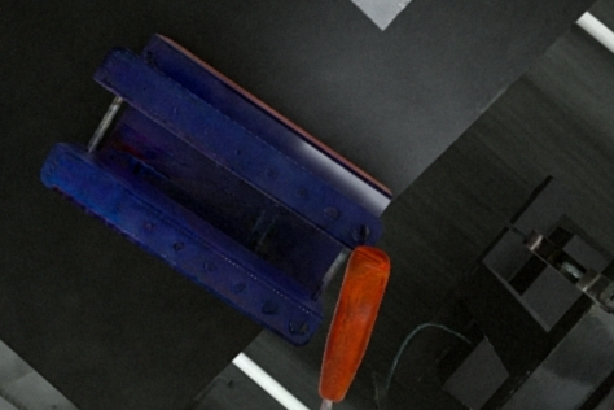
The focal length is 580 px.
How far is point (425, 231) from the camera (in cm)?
141.1
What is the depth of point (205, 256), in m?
0.345
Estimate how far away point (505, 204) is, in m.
1.399
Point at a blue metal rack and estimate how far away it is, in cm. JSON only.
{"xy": [197, 183], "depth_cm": 41.9}
